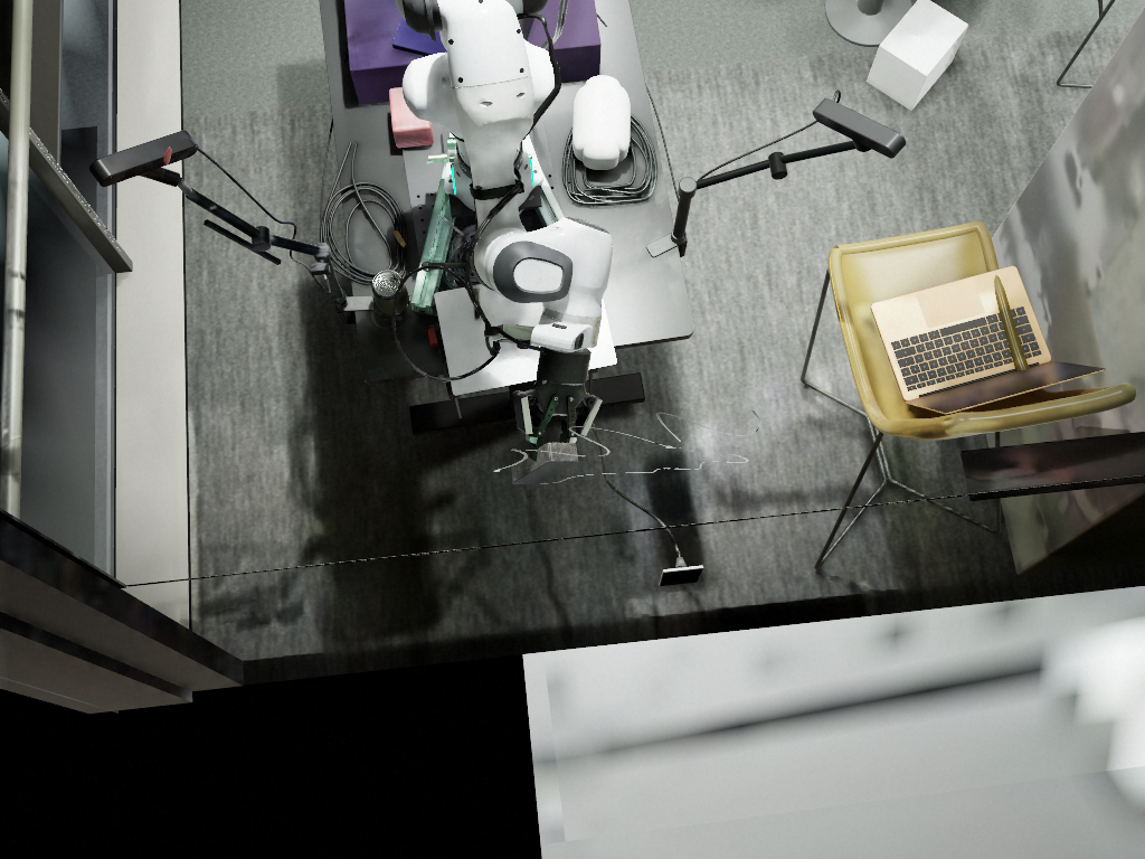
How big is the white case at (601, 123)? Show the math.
Actual size: about 17.3 cm
Opposite edges: (601, 75), (601, 169)
Size in the image = 169 - 75 = 94 px
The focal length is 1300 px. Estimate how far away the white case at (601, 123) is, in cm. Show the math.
Depth = focal length * actual size / size in the image = 1300 * 17.3 / 94 = 239.3 cm
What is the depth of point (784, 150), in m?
3.51
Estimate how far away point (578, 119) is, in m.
2.43
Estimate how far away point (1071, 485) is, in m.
2.29
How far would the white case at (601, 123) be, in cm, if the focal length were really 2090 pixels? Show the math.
Depth = focal length * actual size / size in the image = 2090 * 17.3 / 94 = 384.6 cm
